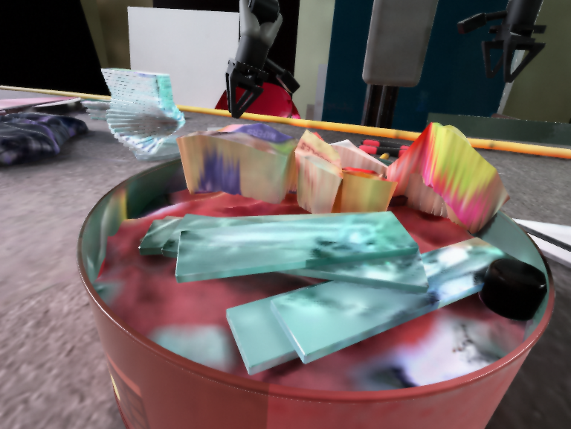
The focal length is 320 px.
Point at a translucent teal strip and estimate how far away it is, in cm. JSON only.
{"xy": [306, 327], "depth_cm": 12.0}
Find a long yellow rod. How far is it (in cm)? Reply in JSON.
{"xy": [262, 118], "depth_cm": 76.7}
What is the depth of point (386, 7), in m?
0.883
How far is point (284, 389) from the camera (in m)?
0.085
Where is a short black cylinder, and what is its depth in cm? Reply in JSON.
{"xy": [514, 298], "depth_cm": 13.7}
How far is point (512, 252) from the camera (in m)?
0.180
